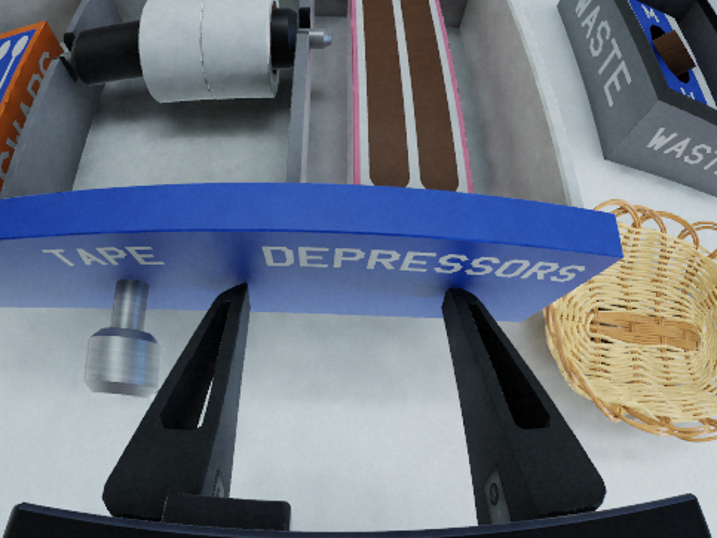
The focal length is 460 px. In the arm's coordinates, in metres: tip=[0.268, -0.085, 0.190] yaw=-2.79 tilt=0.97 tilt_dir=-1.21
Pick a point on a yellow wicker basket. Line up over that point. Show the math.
Yellow wicker basket: at (686, 403)
Spot straight below the gripper: (334, 361)
Error right in the picture ≈ 0.192 m
Error up in the picture ≈ -0.028 m
Picture right, in the arm's axes = (cos(yaw), sin(yaw)) = (cos(-2.79), sin(-2.79)) = (-0.939, -0.344)
Picture up, in the arm's axes = (-sin(yaw), cos(yaw)) = (0.344, -0.939)
Move = error right · picture right + error up · picture up = 0.192 · (-0.939, -0.344) + (-0.028) · (0.344, -0.939) = (-0.190, -0.040) m
Target = tip + move = (0.268, -0.085) + (-0.190, -0.040) = (0.078, -0.125) m
Length of the move = √((-0.190)² + (-0.040)²) = 0.194 m
Lined up before moving (within 0.02 m)? 0.194 ≥ 0.02, so no
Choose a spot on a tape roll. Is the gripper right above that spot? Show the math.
Tape roll: at (233, 60)
Spot straight below the gripper: (334, 361)
Error right in the picture ≈ -0.037 m
Error up in the picture ≈ 0.079 m
Picture right, in the arm's axes = (cos(yaw), sin(yaw)) = (cos(-2.79), sin(-2.79)) = (-0.939, -0.344)
Picture up, in the arm's axes = (-sin(yaw), cos(yaw)) = (0.344, -0.939)
Move = error right · picture right + error up · picture up = -0.037 · (-0.939, -0.344) + 0.079 · (0.344, -0.939) = (0.062, -0.061) m
Target = tip + move = (0.268, -0.085) + (0.062, -0.061) = (0.330, -0.146) m
Length of the move = √(0.062² + (-0.061)²) = 0.087 m
Lined up (within 0.02 m)? 0.087 ≥ 0.02, so no
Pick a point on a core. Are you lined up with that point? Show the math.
Core: at (676, 52)
Spot straight below the gripper: (334, 361)
Error right in the picture ≈ 0.248 m
Error up in the picture ≈ 0.211 m
Picture right, in the arm's axes = (cos(yaw), sin(yaw)) = (cos(-2.79), sin(-2.79)) = (-0.939, -0.344)
Picture up, in the arm's axes = (-sin(yaw), cos(yaw)) = (0.344, -0.939)
Move = error right · picture right + error up · picture up = 0.248 · (-0.939, -0.344) + 0.211 · (0.344, -0.939) = (-0.160, -0.283) m
Target = tip + move = (0.268, -0.085) + (-0.160, -0.283) = (0.108, -0.368) m
Length of the move = √((-0.160)² + (-0.283)²) = 0.325 m
Lined up (within 0.02 m)? 0.325 ≥ 0.02, so no
